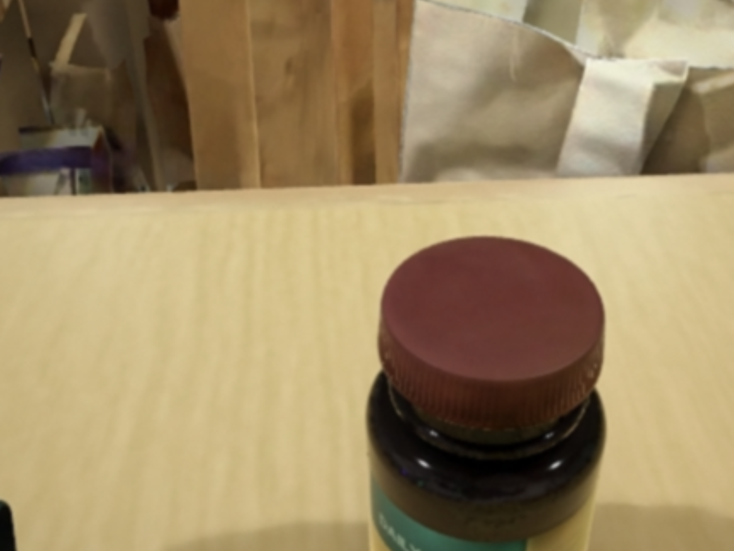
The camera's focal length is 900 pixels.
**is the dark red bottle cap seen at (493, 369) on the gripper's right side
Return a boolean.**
True

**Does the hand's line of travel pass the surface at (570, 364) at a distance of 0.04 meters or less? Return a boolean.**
True

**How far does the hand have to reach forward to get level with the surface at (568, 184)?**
26 centimeters or so.

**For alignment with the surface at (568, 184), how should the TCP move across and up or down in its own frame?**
The gripper should go 6 centimeters right and 2 centimeters down.

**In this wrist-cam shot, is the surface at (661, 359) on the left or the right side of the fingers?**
Looks like right.

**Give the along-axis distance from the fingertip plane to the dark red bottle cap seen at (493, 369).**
Approximately 4 centimeters.

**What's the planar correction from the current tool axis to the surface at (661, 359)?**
To center the surface at (661, 359) on the tool axis, the gripper moves 8 centimeters right and 5 centimeters down.

